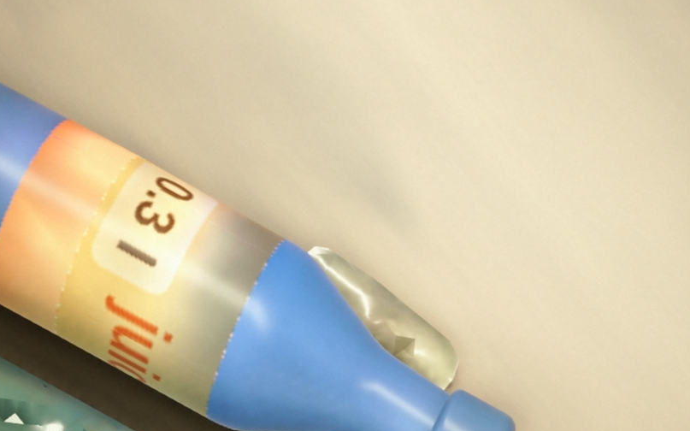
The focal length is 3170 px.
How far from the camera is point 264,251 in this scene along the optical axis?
54.4 cm

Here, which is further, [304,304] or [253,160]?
[253,160]

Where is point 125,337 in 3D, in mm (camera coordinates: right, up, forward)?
(-38, -21, 541)

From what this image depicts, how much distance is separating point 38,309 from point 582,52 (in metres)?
0.115

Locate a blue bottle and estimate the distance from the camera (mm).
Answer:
(132,304), 539 mm

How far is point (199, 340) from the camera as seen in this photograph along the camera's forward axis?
53.8 centimetres

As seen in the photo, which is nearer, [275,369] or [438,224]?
[275,369]

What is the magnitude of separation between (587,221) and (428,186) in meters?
0.030

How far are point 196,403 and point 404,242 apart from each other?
0.055m

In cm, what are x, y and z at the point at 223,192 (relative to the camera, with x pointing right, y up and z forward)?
(-2.2, 0.4, 57.7)

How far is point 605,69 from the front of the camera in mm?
586

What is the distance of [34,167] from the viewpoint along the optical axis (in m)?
0.542

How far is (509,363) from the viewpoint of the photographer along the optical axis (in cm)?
57.1

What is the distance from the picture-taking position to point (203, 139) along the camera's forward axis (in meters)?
0.580

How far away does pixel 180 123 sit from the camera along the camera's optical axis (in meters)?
0.580

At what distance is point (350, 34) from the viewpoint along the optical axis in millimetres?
586

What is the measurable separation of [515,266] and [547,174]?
0.018 metres
